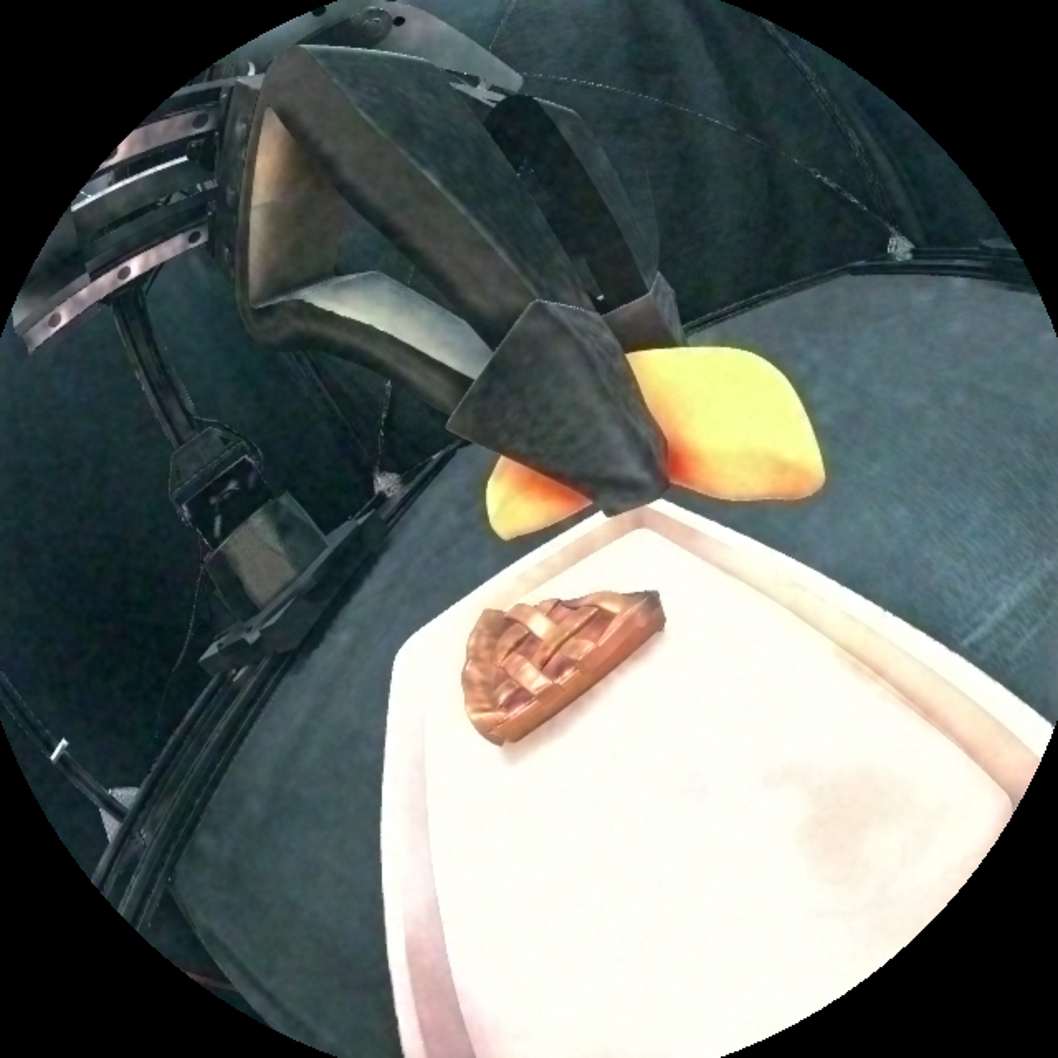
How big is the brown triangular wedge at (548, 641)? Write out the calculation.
Physical span ~ 5.8 cm
Edges: (464, 704), (614, 592)
Span in pixels = sqrt((614 - 464)**2 + (704 - 592)**2) = 187 px
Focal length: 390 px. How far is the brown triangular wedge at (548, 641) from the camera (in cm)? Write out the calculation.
Distance from the camera = focal length * physical span / span in pixels = 390 * 5.8 / 187 = 12.1 cm
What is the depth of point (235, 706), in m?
0.217
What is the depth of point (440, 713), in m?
0.140
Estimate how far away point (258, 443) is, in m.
0.529
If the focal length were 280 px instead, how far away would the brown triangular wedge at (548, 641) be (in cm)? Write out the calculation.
Distance from the camera = focal length * physical span / span in pixels = 280 * 5.8 / 187 = 8.7 cm
